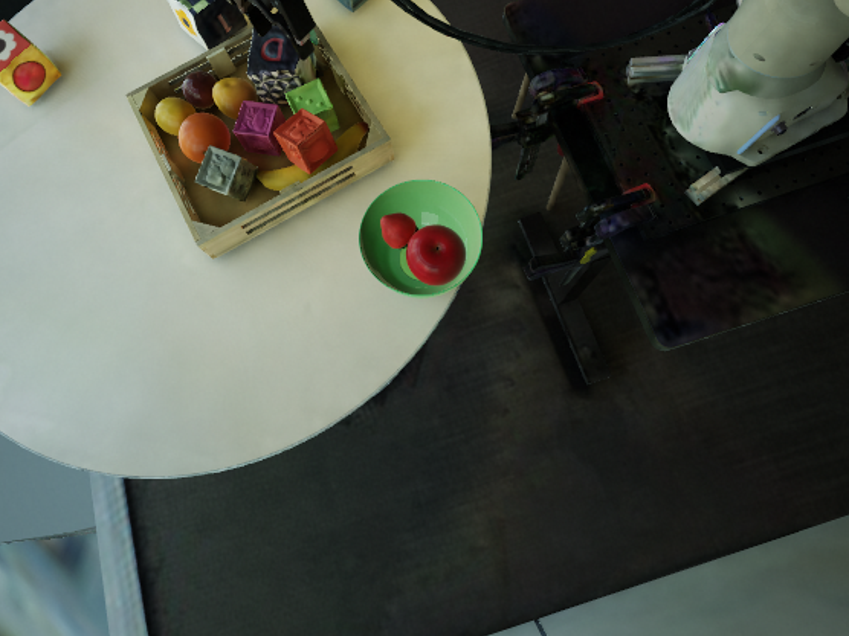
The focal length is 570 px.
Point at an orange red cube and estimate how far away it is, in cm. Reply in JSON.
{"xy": [295, 133], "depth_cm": 75.8}
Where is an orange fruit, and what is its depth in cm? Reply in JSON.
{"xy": [196, 130], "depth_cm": 79.7}
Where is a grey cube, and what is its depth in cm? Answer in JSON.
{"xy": [232, 176], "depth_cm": 78.2}
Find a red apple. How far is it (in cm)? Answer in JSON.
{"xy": [443, 249], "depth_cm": 70.1}
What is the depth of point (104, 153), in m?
0.89
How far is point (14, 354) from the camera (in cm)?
81.1
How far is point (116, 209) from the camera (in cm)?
86.1
